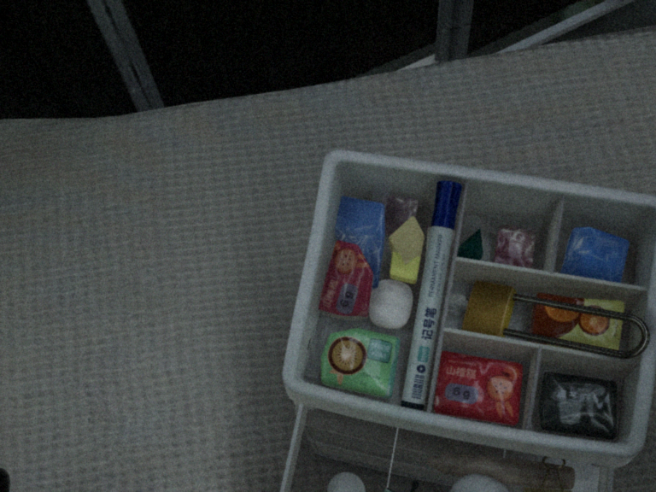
Question: How far does the black packet @ 580,403 lie from the point of view of this shot? Tell me briefly.
Answer: From the lens, the black packet @ 580,403 is about 55.3 cm away.

Question: How far does the small wrapped sweet @ 521,243 lie from the point of view of this shot? Tell me briefly.
Answer: From the lens, the small wrapped sweet @ 521,243 is about 59.8 cm away.

Question: How far does the point at 374,14 lie from the point of view of this shot? Tell me briefly.
Answer: From the lens, the point at 374,14 is about 145.0 cm away.

Question: How far does the small yellow block @ 406,249 lie from the point of view of this shot? Tell me briefly.
Answer: From the lens, the small yellow block @ 406,249 is about 58.6 cm away.

Question: How far does the yellow brass padlock @ 493,315 lie from the point of view of this shot? Tell me briefly.
Answer: From the lens, the yellow brass padlock @ 493,315 is about 57.5 cm away.

